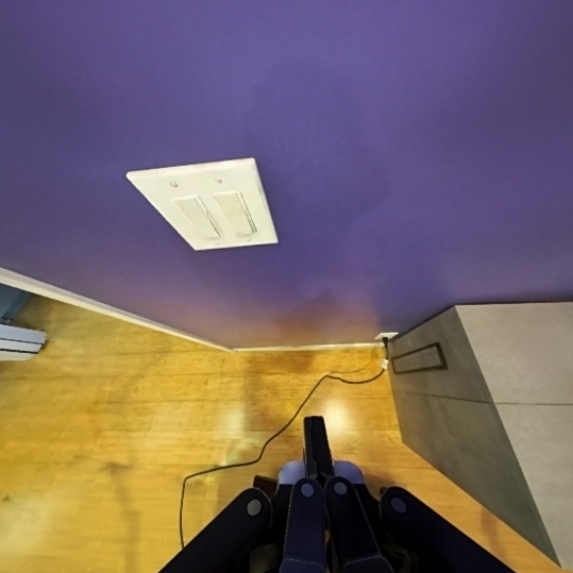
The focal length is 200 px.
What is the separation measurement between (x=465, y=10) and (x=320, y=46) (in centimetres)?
8.2

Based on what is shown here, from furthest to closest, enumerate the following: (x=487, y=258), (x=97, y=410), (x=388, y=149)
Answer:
(x=97, y=410) > (x=487, y=258) > (x=388, y=149)

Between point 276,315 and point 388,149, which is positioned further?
point 276,315

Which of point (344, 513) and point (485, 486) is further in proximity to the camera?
point (485, 486)

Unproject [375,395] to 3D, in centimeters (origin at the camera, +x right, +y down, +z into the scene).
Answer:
(50.0, 56.2, 112.7)

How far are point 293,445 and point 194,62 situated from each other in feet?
4.506

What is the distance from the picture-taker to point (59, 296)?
453mm

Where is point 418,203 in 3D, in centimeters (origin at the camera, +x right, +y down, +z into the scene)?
(15.9, -10.4, 21.5)

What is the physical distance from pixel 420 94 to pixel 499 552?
1.575 m

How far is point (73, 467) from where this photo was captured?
4.191 feet

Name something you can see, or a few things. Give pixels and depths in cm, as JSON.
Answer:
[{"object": "light switch", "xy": [203, 230], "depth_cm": 25.2}]

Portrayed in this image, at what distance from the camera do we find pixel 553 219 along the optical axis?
0.767ft

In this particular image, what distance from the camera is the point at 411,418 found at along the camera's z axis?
0.890 meters

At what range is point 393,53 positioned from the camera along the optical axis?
104 millimetres

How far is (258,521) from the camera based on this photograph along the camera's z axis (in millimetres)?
72

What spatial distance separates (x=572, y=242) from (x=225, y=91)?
0.528 m

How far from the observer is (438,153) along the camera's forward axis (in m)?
0.160

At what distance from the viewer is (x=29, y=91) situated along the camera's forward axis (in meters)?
0.133
